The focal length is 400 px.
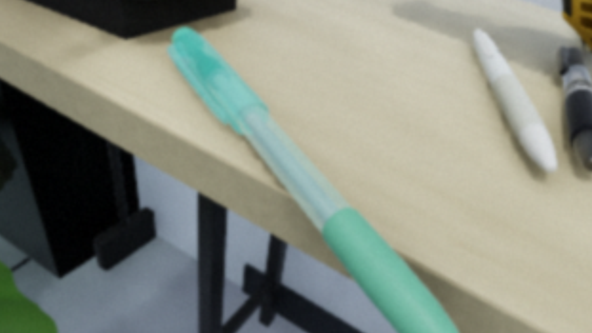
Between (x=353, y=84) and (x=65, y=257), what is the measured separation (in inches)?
36.67

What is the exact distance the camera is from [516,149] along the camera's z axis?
12.4cm

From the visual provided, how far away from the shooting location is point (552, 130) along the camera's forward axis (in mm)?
140

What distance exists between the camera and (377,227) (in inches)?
3.50

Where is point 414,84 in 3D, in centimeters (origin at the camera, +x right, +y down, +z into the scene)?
(5.1, -3.4, 15.6)

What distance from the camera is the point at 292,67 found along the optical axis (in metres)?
0.152

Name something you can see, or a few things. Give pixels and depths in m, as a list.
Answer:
- white pen (520, 120): 0.124 m
- green pen (377, 282): 0.068 m
- black pen (589, 147): 0.112 m

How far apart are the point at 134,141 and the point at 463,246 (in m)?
0.093

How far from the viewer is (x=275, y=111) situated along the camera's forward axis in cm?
12.4

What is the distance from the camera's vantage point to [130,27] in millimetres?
149

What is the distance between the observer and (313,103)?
131 millimetres

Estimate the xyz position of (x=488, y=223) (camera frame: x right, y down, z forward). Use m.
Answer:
(0.050, 0.014, 0.093)

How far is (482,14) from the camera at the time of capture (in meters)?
0.283
